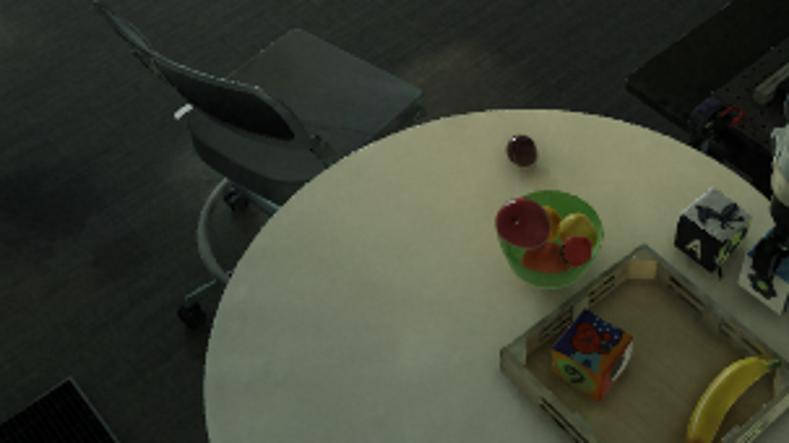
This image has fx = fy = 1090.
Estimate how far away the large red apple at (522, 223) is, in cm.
155.4
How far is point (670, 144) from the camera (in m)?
1.798
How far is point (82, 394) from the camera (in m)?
2.705
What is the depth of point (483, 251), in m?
1.658
